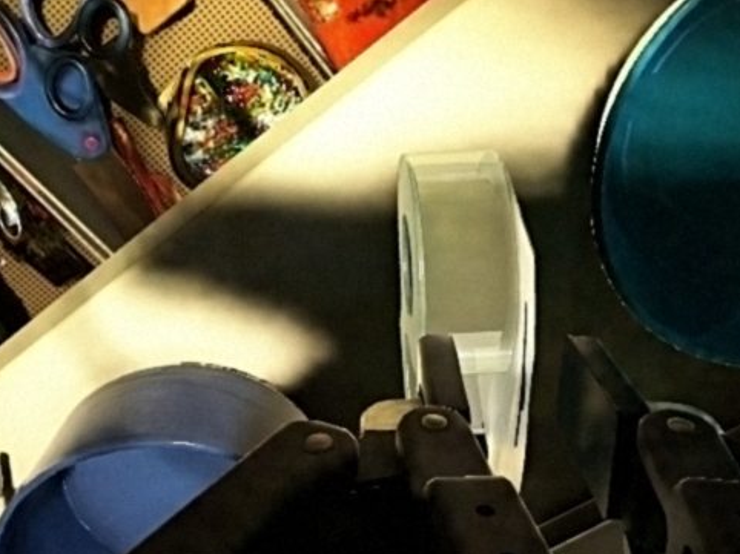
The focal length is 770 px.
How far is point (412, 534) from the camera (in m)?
0.12
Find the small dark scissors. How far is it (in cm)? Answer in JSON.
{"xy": [106, 66], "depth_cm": 38.3}
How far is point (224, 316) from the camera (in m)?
0.25
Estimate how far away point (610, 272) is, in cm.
20.3
